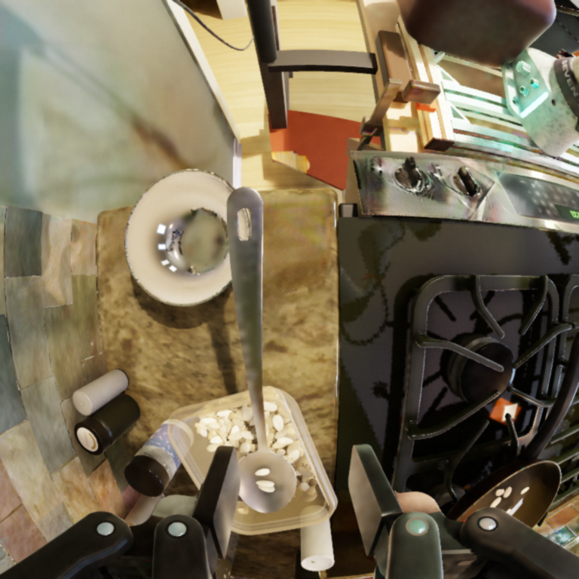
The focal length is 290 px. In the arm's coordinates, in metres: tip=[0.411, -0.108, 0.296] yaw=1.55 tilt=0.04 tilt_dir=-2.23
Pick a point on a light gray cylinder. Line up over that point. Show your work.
Light gray cylinder: at (111, 381)
Spot straight below the gripper: (298, 340)
Offset right in the picture ~ -0.215 m
Offset up in the picture ~ -0.052 m
Picture right, in the arm's axes = (cos(yaw), sin(yaw)) = (cos(1.55), sin(1.55)) = (0.021, 1.000)
Picture up, in the arm's axes = (-sin(yaw), cos(yaw)) = (-1.000, 0.021)
Move = offset right * picture right + offset up * picture up = -0.215 * (0.021, 1.000) + (-0.052) * (-1.000, 0.021) = (0.047, -0.216) m
Goal = tip + move = (0.411, -0.108) + (0.047, -0.216) = (0.458, -0.324) m
Length of the move = sqrt(0.047**2 + (-0.216)**2) = 0.221 m
Already lined up (within 0.02 m)? 0.221 >= 0.02, so no
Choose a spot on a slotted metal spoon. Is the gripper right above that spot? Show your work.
Slotted metal spoon: at (248, 305)
Spot straight below the gripper: (298, 340)
Offset right in the picture ~ -0.033 m
Offset up in the picture ~ 0.049 m
Picture right, in the arm's axes = (cos(yaw), sin(yaw)) = (cos(1.55), sin(1.55)) = (0.021, 1.000)
Picture up, in the arm's axes = (-sin(yaw), cos(yaw)) = (-1.000, 0.021)
Move = offset right * picture right + offset up * picture up = -0.033 * (0.021, 1.000) + 0.049 * (-1.000, 0.021) = (-0.050, -0.032) m
Goal = tip + move = (0.411, -0.108) + (-0.050, -0.032) = (0.361, -0.140) m
Length of the move = sqrt((-0.050)**2 + (-0.032)**2) = 0.059 m
Lined up (within 0.02 m)? 0.059 >= 0.02, so no
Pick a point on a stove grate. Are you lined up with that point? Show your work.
Stove grate: at (415, 369)
Spot straight below the gripper: (298, 340)
Offset right in the picture ~ 0.119 m
Offset up in the picture ~ -0.026 m
Picture right, in the arm's axes = (cos(yaw), sin(yaw)) = (cos(1.55), sin(1.55)) = (0.021, 1.000)
Picture up, in the arm's axes = (-sin(yaw), cos(yaw)) = (-1.000, 0.021)
Move = offset right * picture right + offset up * picture up = 0.119 * (0.021, 1.000) + (-0.026) * (-1.000, 0.021) = (0.028, 0.118) m
Goal = tip + move = (0.411, -0.108) + (0.028, 0.118) = (0.439, 0.010) m
Length of the move = sqrt(0.028**2 + 0.118**2) = 0.121 m
Lined up (within 0.02 m)? 0.121 >= 0.02, so no
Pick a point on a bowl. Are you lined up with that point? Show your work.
Bowl: at (171, 245)
Spot straight below the gripper: (298, 340)
Offset right in the picture ~ -0.138 m
Offset up in the picture ~ 0.101 m
Picture right, in the arm's axes = (cos(yaw), sin(yaw)) = (cos(1.55), sin(1.55)) = (0.021, 1.000)
Picture up, in the arm's axes = (-sin(yaw), cos(yaw)) = (-1.000, 0.021)
Move = offset right * picture right + offset up * picture up = -0.138 * (0.021, 1.000) + 0.101 * (-1.000, 0.021) = (-0.104, -0.136) m
Goal = tip + move = (0.411, -0.108) + (-0.104, -0.136) = (0.307, -0.244) m
Length of the move = sqrt((-0.104)**2 + (-0.136)**2) = 0.171 m
Lined up (within 0.02 m)? 0.171 >= 0.02, so no
